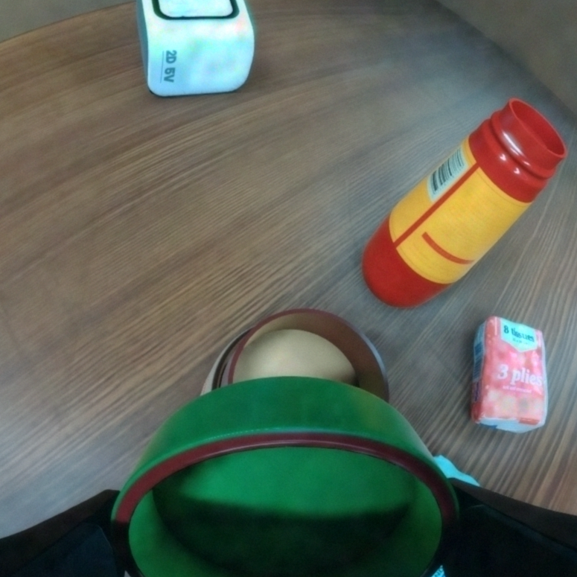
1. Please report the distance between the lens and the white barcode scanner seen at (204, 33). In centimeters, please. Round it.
Its depth is about 27 centimetres.
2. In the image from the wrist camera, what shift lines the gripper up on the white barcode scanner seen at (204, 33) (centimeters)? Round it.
5 centimetres left and 21 centimetres up.
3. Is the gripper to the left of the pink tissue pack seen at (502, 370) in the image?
Yep
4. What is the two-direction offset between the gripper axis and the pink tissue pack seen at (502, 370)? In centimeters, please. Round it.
The gripper should go 15 centimetres right and 3 centimetres down.
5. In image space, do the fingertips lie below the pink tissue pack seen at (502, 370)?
Yep.
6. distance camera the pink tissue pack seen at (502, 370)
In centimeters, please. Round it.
I'd estimate 21 centimetres.
